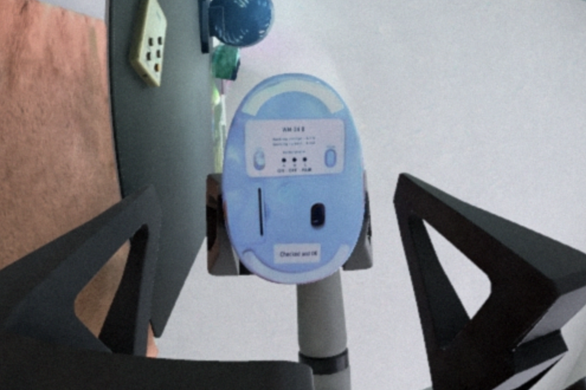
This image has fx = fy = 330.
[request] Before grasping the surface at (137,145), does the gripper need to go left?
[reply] Yes.
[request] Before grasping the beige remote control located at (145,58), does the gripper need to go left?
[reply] Yes.
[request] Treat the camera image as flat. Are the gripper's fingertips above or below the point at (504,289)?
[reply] Above.
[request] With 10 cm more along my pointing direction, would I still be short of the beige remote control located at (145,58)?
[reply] Yes.
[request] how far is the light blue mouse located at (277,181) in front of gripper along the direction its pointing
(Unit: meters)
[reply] Around 0.015 m.
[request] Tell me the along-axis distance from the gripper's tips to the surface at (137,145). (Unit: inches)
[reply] Around 5.8 in.
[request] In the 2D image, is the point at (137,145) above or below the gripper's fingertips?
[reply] Above.
